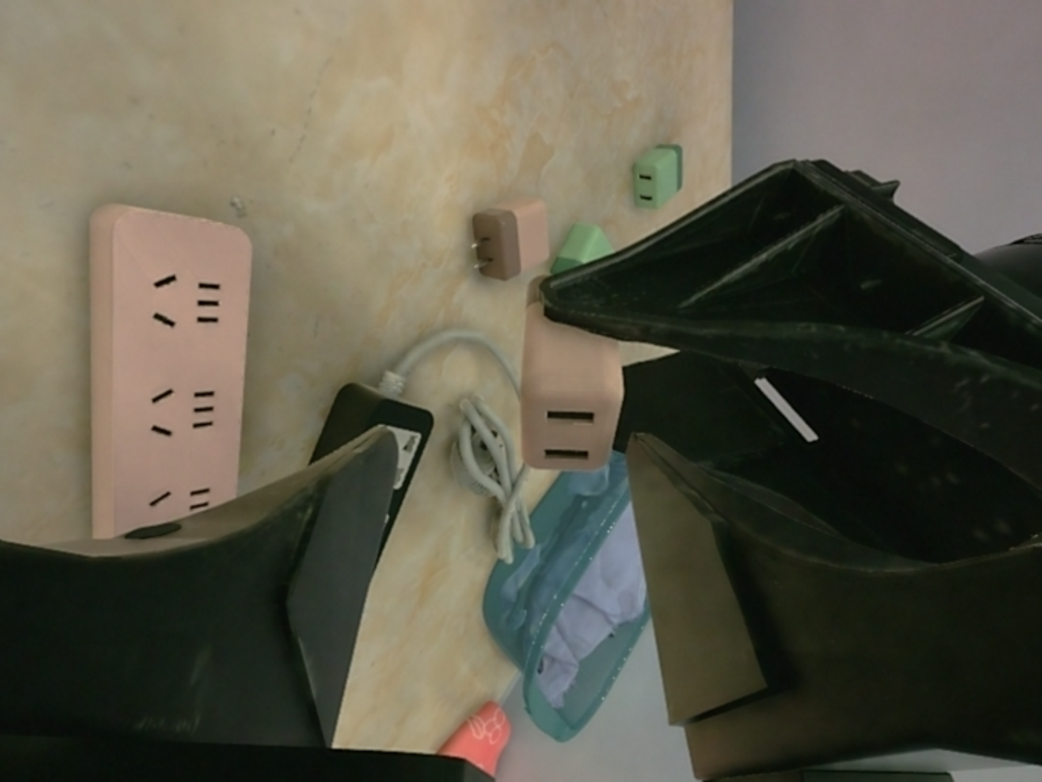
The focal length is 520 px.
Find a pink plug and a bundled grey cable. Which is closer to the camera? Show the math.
Pink plug: pixel (552, 384), depth ≈ 12.8 cm
Bundled grey cable: pixel (470, 471), depth ≈ 34.3 cm
Comparison: 12.8 < 34.3
Answer: pink plug
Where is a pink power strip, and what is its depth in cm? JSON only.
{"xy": [198, 303], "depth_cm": 19.6}
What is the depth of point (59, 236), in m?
0.178
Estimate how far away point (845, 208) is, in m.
0.131
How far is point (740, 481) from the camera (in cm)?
16.0
